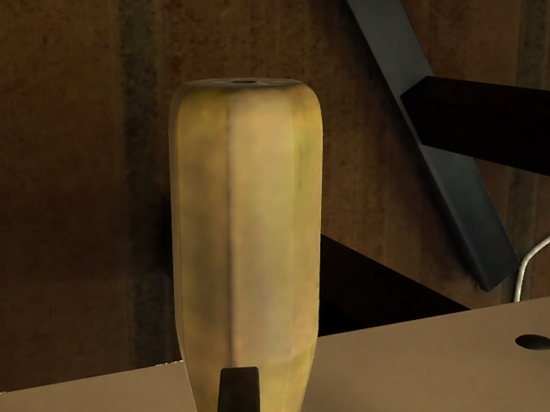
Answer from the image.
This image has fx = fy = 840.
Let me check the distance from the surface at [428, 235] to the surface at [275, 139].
Best guess: 1.082 m.
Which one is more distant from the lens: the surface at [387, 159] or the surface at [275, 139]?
The surface at [387, 159] is further.
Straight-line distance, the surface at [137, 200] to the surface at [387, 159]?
I get 0.362 m.
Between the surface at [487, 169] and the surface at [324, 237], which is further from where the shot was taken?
It would be the surface at [487, 169].
